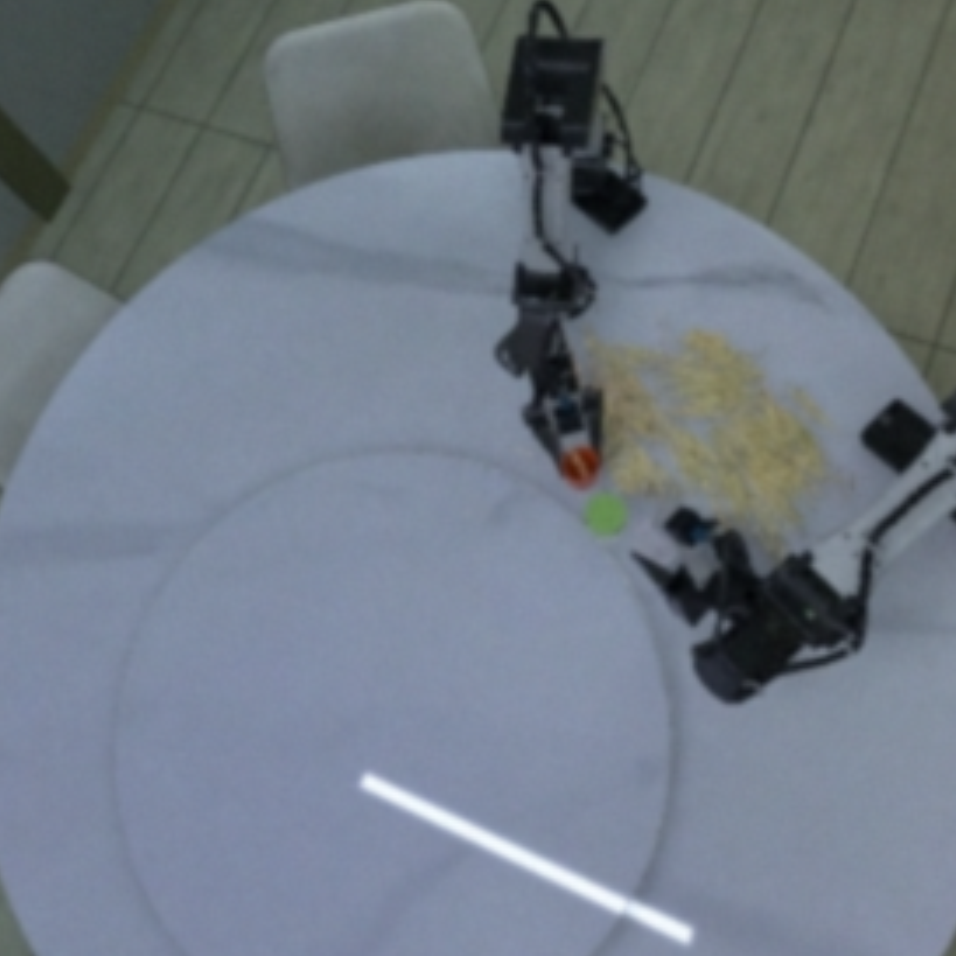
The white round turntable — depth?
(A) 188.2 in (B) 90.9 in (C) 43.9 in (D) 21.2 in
(C)
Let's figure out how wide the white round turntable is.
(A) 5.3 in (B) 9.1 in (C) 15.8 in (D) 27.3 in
(D)
